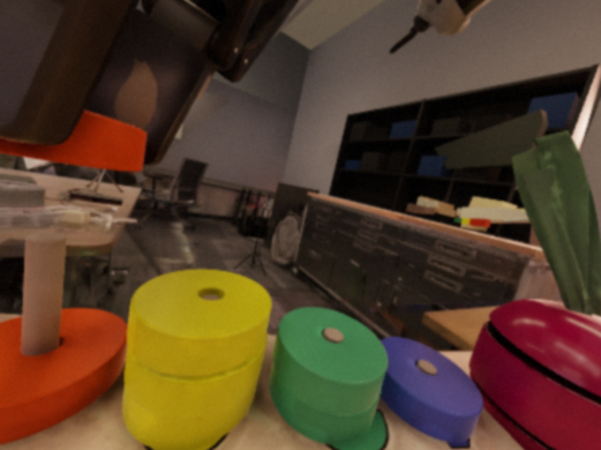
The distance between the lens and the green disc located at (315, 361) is 2.6 in.
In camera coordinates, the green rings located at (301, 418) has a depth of 2.6 in.
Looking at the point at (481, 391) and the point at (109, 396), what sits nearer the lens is the point at (109, 396).
